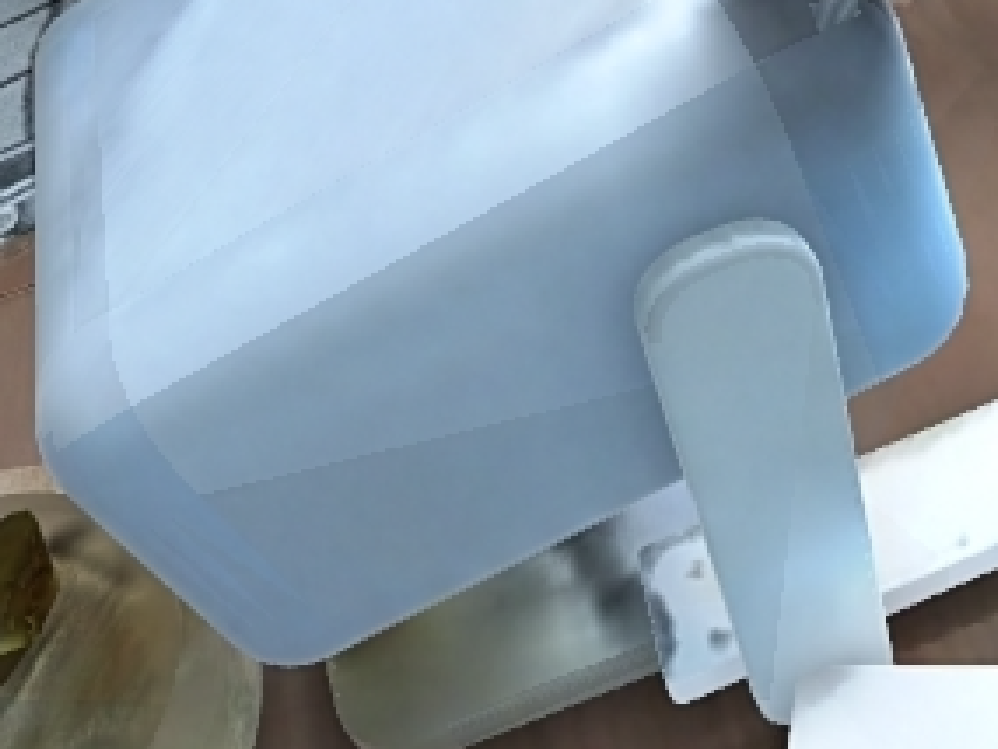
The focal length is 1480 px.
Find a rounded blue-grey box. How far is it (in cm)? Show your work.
Pixel: (376, 348)
Edges: (123, 545), (913, 80)
Span in pixels = √((913 − 123)² + (545 − 80)²) = 917 px
Physical span ≈ 16.9 cm
Distance from the camera = focal length × physical span ÷ span in pixels = 1480 × 16.9 ÷ 917 = 27.3 cm
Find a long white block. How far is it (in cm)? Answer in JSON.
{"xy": [933, 484], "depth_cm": 38.1}
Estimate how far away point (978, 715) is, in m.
0.33
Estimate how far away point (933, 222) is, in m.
0.28
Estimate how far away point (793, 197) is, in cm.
26.2
